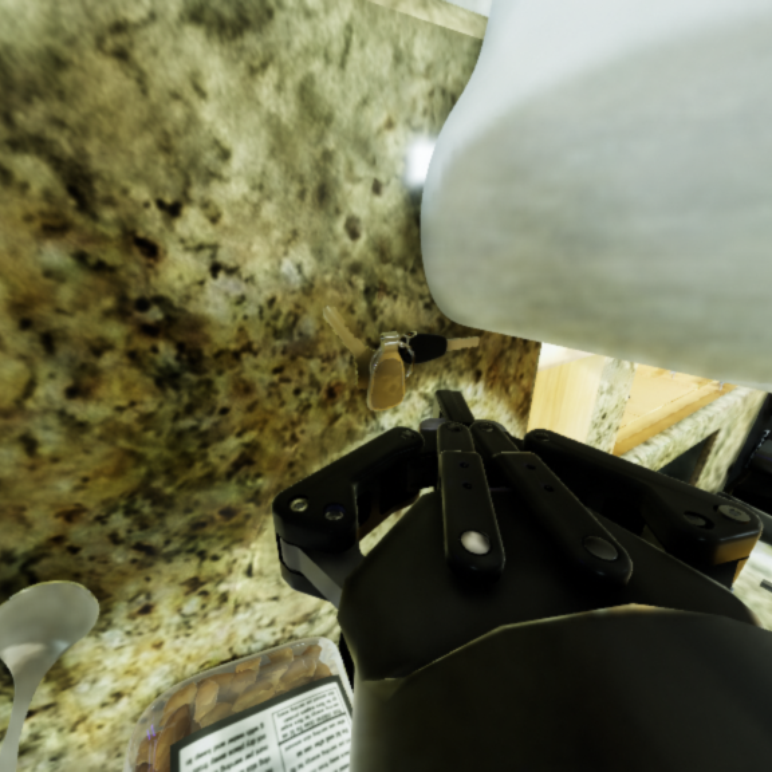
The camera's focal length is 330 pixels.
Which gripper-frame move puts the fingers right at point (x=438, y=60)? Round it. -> 0 in to the left, 6 in up and 1 in forward, relative to the hand.
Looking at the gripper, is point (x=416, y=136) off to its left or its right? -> My answer: left.
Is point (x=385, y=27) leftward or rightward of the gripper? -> Point (x=385, y=27)? left.
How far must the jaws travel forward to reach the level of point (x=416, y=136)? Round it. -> Something like 1 in.
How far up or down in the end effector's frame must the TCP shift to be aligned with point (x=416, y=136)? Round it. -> The gripper's vertical error to point (x=416, y=136), expressed in its own frame, is 5 in up.
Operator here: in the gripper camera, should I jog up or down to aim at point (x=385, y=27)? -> Up from the camera's view.
